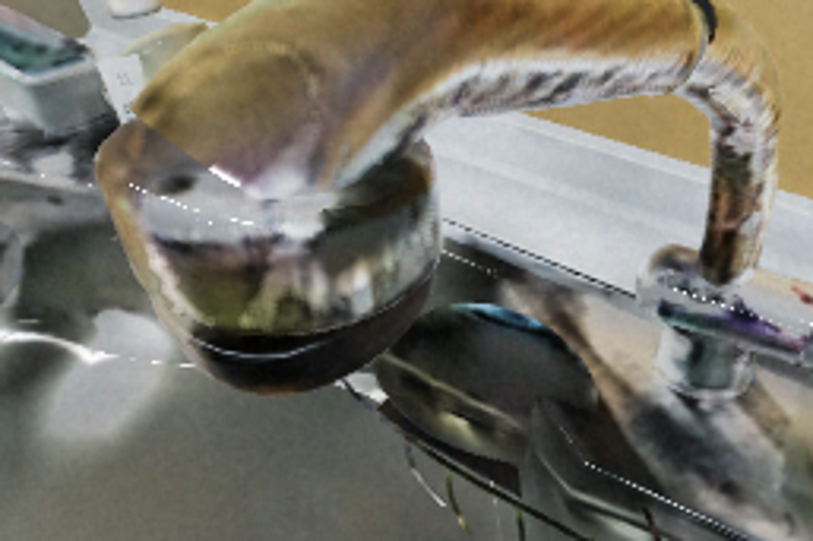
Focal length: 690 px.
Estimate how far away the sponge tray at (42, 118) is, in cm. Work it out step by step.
True size: about 8.0 cm
Opposite edges: (0, 99), (37, 22)
Apparent size = sqrt((37 - 0)^2 + (99 - 22)^2) = 85 px
Depth = focal length * true size / apparent size = 690 * 8.0 / 85 = 64.9 cm
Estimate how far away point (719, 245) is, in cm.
33.7
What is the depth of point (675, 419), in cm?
38.5
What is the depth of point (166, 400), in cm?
63.8
